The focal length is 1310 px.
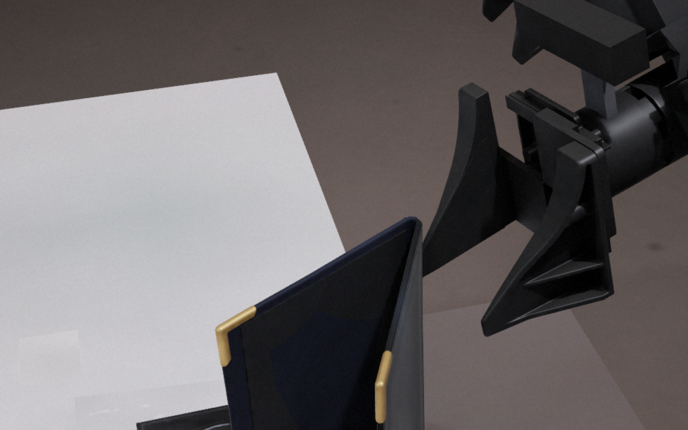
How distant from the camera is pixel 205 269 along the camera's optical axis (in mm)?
1129

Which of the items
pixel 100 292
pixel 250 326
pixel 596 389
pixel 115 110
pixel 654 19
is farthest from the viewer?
pixel 596 389

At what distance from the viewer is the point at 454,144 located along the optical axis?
2750 millimetres

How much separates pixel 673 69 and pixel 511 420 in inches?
51.59

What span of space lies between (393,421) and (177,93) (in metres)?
0.739

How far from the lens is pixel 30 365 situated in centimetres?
103.1

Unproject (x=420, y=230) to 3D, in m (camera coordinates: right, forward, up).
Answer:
(0.046, 0.792, -0.010)

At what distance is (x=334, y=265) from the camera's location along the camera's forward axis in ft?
2.514

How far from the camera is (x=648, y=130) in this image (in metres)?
0.785

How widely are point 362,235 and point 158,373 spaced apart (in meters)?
1.484

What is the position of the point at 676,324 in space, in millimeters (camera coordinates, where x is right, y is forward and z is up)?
(565, 2231, -187)

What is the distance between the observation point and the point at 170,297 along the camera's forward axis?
109.7 centimetres

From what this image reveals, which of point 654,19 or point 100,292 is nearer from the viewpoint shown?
point 654,19

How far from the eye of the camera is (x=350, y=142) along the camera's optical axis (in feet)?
9.108

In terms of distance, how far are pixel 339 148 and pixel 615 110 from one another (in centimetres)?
198.2

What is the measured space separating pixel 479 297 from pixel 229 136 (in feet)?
3.554

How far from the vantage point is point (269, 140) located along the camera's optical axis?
130.5cm

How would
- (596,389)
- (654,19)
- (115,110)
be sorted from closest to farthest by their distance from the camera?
(654,19)
(115,110)
(596,389)

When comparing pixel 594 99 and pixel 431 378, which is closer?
pixel 594 99

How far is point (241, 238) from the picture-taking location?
3.825 ft

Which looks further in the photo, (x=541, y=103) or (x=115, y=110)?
(x=115, y=110)

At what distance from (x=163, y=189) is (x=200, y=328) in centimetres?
21.8

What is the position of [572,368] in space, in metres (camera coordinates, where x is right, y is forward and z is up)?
(0.374, 2.148, -0.251)
